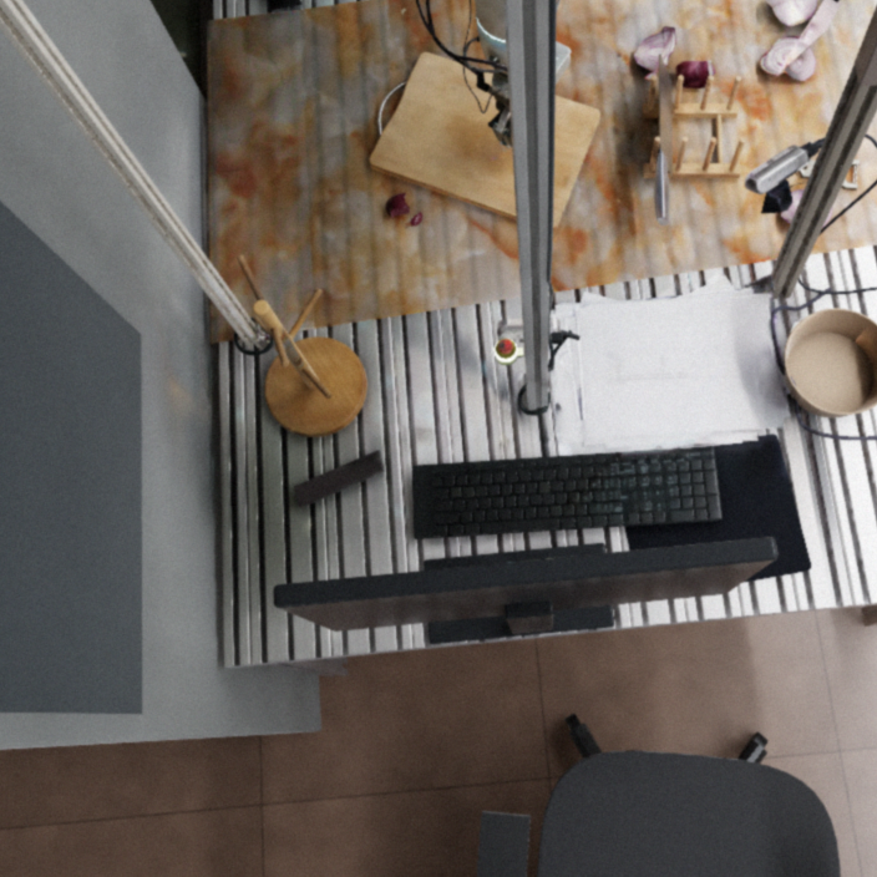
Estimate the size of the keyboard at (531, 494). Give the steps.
Physical span ≈ 45.7 cm
Edge pixels: (412, 502), (718, 483)
Span in pixels = sqrt((718 - 412)^2 + (502 - 483)^2) = 307 px
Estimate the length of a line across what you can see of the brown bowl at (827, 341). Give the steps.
Physical span ≈ 17.1 cm
Edge pixels: (840, 308), (840, 417)
Span in pixels = 417 - 308 = 109 px
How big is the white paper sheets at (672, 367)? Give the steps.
Physical span ≈ 29.8 cm
Edge pixels: (581, 374), (776, 360)
Span in pixels = sqrt((776 - 581)^2 + (374 - 360)^2) = 196 px
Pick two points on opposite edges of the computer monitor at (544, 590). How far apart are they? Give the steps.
Physical span ≈ 53.1 cm
Edge pixels: (294, 614), (761, 570)
Span in pixels = sqrt((761 - 294)^2 + (614 - 570)^2) = 469 px
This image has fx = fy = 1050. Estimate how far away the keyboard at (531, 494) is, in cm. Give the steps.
Depth = focal length * physical span / span in pixels = 1050 * 45.7 / 307 = 156.3 cm
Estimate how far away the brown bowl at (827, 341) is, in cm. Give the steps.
Depth = focal length * physical span / span in pixels = 1050 * 17.1 / 109 = 164.7 cm
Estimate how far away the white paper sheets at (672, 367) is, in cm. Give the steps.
Depth = focal length * physical span / span in pixels = 1050 * 29.8 / 196 = 159.6 cm
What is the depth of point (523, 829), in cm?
150.7
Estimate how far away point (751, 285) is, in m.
1.670
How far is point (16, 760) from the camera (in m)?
2.238
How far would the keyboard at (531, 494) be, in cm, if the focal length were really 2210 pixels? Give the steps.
Depth = focal length * physical span / span in pixels = 2210 * 45.7 / 307 = 329.0 cm
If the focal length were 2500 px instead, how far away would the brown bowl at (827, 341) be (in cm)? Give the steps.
Depth = focal length * physical span / span in pixels = 2500 * 17.1 / 109 = 392.2 cm
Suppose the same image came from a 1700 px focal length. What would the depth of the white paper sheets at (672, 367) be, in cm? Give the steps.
Depth = focal length * physical span / span in pixels = 1700 * 29.8 / 196 = 258.5 cm
